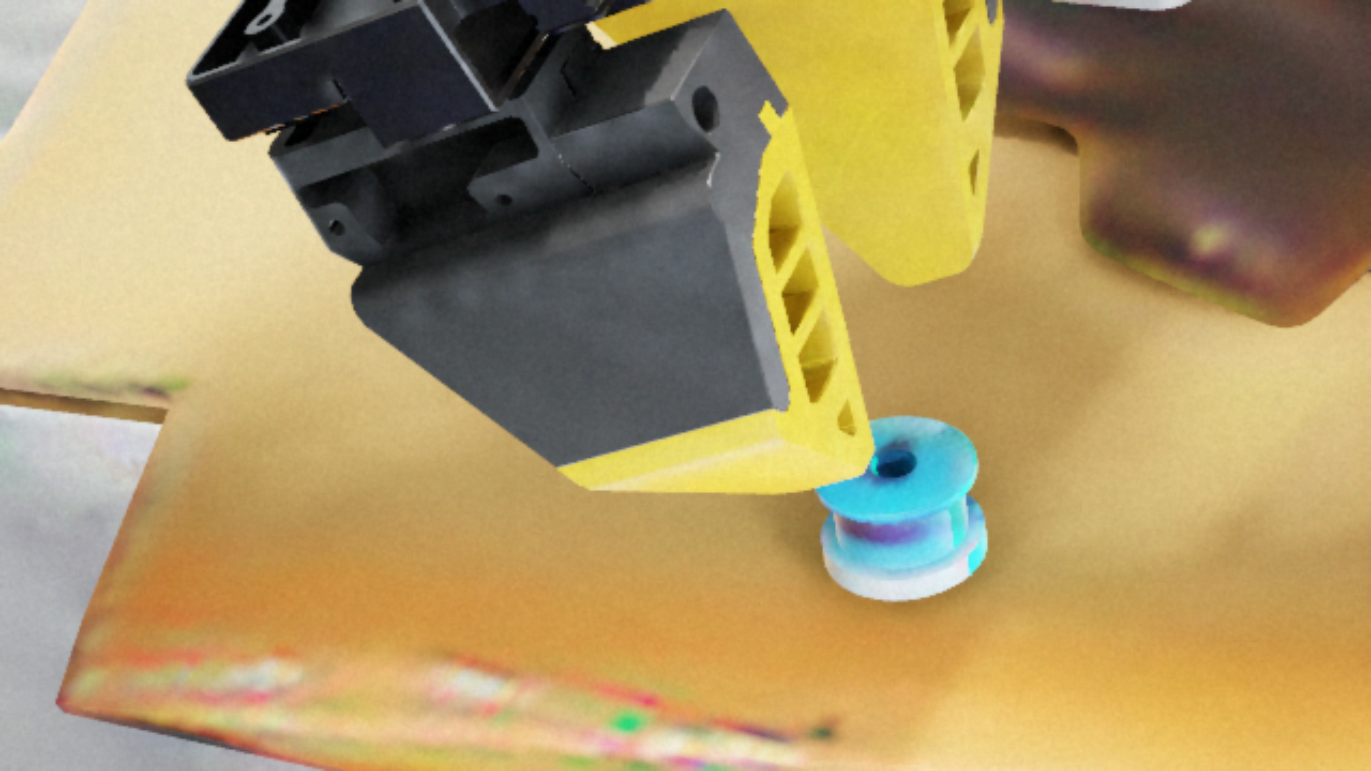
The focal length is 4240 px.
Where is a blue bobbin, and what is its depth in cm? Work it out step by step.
Location: (907, 549)
Edges: (888, 417), (911, 599)
Span in pixels = sqrt((911 - 888)^2 + (599 - 417)^2) = 183 px
True span ≈ 2.8 cm
Depth = focal length * true span / span in pixels = 4240 * 2.8 / 183 = 64.9 cm
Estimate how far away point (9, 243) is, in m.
0.718
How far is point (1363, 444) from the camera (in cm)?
62.1
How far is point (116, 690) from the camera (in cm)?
61.7
